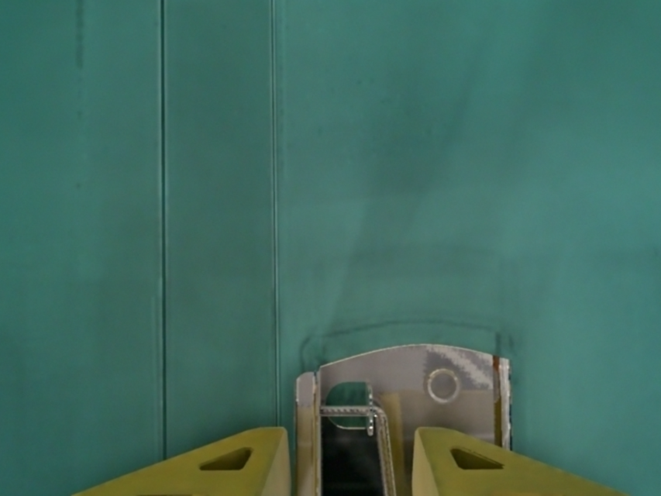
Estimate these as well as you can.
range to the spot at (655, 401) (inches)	4.0
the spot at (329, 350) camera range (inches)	4.1
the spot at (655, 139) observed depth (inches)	4.2
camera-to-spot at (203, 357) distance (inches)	4.1
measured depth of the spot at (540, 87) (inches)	4.2
